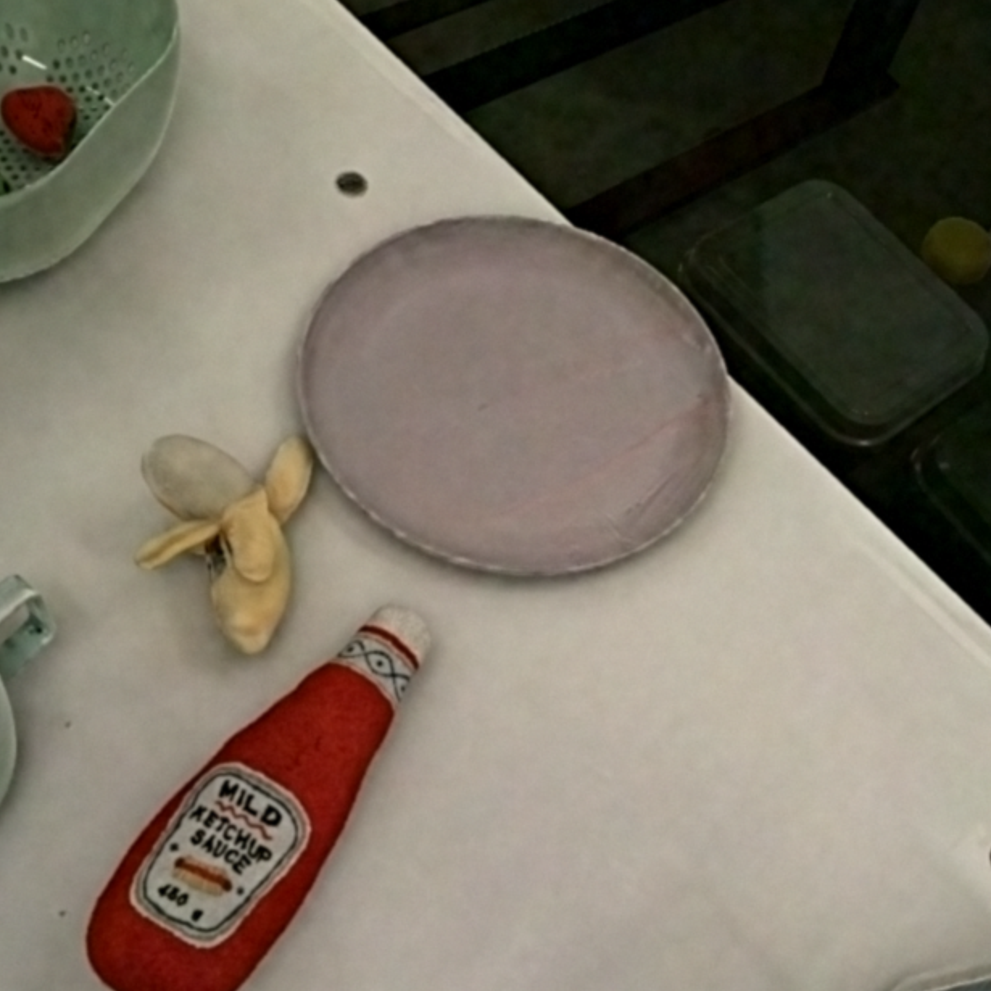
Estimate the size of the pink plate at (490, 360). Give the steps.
True span ≈ 27.3 cm
Opposite edges: (296, 394), (731, 394)
Apparent span = 731 − 296 = 435 px
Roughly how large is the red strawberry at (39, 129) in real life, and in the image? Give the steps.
True span ≈ 4.1 cm
Opposite edges: (39, 85), (39, 154)
Apparent span = 154 − 85 = 69 px
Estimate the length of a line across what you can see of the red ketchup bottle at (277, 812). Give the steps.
True span ≈ 7.3 cm
Opposite edges: (209, 760), (330, 854)
Apparent span = √((330 − 209)² + (854 − 760)²) = 153 px
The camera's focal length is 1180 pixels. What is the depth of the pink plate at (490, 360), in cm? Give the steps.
Distance = focal length × true span ÷ apparent span = 1180 × 27.3 ÷ 435 = 74.1 cm
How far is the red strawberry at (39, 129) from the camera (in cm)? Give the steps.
Distance = focal length × true span ÷ apparent span = 1180 × 4.1 ÷ 69 = 70.1 cm
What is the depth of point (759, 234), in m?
1.453
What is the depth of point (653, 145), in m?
1.706
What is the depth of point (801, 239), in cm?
146.3
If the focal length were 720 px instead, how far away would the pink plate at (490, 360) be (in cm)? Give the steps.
Distance = focal length × true span ÷ apparent span = 720 × 27.3 ÷ 435 = 45.2 cm
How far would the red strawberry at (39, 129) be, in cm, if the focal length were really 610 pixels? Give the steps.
Distance = focal length × true span ÷ apparent span = 610 × 4.1 ÷ 69 = 36.2 cm
